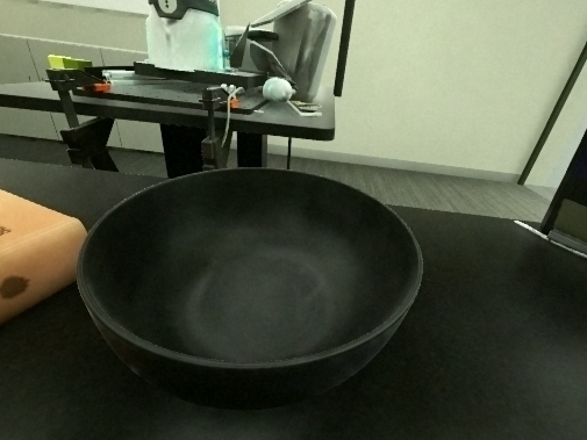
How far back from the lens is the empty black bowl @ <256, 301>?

0.186 m.

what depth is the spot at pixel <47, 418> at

0.134 m.

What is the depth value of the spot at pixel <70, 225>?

0.188 m.

